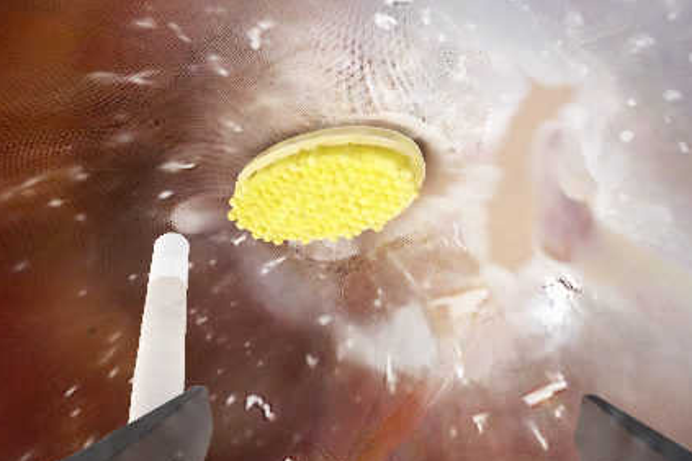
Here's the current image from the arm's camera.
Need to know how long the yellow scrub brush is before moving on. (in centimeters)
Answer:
11.8 cm.
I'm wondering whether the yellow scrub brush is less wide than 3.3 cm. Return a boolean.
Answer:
False
